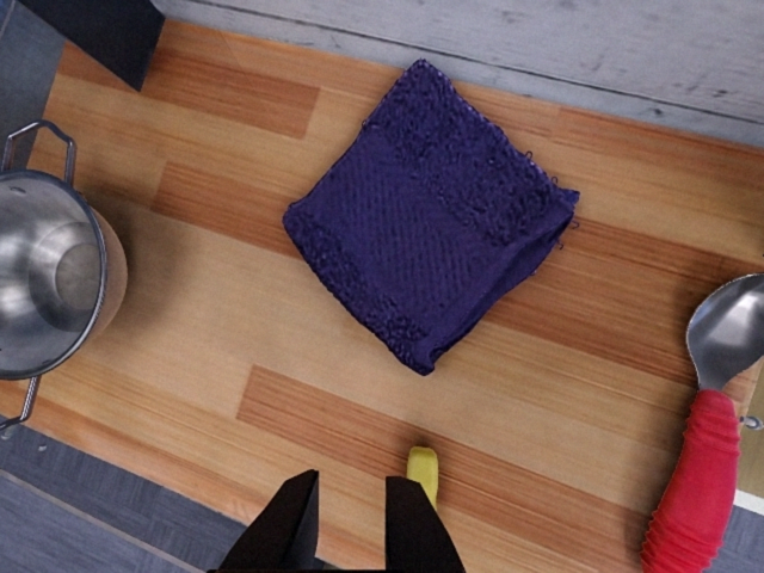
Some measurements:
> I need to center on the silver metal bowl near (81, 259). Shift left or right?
I'd say left.
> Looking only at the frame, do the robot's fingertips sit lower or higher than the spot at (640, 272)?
In the frame, the robot's fingertips appear lower than the spot at (640, 272).
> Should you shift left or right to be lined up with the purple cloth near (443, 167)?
Right, I think.
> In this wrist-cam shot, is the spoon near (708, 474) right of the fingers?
yes
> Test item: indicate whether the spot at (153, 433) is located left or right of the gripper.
Left!
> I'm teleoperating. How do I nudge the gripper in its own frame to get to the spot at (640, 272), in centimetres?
Move 12.9 cm right, 8.5 cm up and 2.9 cm forward.
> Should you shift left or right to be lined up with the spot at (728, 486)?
For the spot at (728, 486), it's right.
